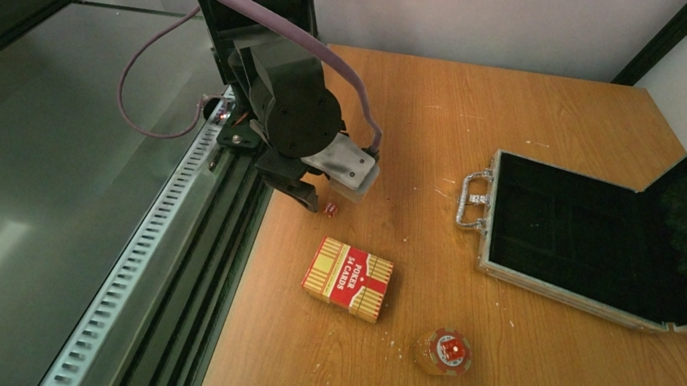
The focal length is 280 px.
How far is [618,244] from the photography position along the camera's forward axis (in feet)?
1.27

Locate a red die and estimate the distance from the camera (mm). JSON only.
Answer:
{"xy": [456, 351], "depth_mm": 248}

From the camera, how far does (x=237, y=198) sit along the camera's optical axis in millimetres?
430

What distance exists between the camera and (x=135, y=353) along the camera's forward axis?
1.015 ft

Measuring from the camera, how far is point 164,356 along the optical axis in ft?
1.03

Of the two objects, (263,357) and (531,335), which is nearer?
(263,357)

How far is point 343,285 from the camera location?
12.45 inches

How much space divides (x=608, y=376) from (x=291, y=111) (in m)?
0.44

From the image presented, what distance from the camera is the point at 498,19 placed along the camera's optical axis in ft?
1.97

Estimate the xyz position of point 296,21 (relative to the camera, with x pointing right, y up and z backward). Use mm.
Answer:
(-40, 147, -239)

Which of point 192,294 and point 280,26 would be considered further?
point 192,294

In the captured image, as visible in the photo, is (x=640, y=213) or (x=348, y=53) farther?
(x=348, y=53)

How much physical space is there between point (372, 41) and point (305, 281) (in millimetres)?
609

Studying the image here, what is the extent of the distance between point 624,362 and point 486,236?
0.20 meters

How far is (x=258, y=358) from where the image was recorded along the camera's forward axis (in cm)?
31.0

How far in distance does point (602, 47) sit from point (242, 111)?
0.78m

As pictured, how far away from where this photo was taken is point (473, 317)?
1.123 feet

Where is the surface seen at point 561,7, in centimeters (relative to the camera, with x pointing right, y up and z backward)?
(44.2, 37.6, -56.4)
